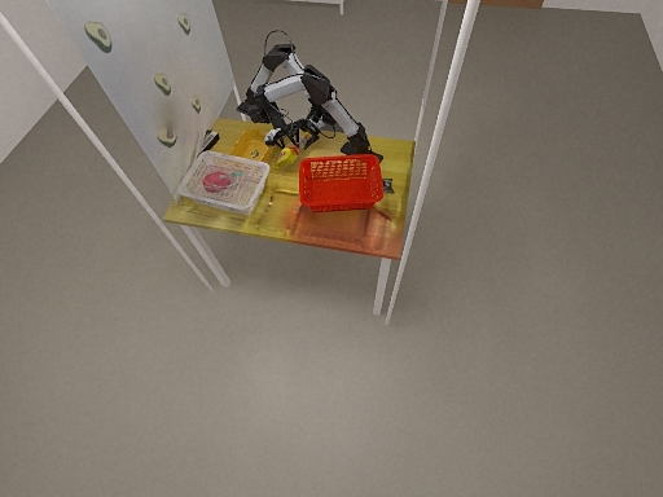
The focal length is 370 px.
depth reading for the yellow pasta bag at (x=288, y=154) (meters) = 1.60
range the red plastic basket at (x=343, y=197) to the yellow pasta bag at (x=288, y=154) (meters) = 0.31
the red plastic basket at (x=343, y=197) z-depth (meters) = 1.58
distant one of the spot at pixel (x=320, y=86), the spot at pixel (x=299, y=148) = spot at pixel (x=299, y=148)
measured depth of the spot at pixel (x=319, y=93) (meters) = 1.41
the spot at pixel (x=328, y=102) / the spot at pixel (x=303, y=174) distance (meters) = 0.30
sensor-to-spot at pixel (x=350, y=122) distance (meters) = 1.54
the spot at pixel (x=328, y=102) z distance from camera (meters) = 1.45
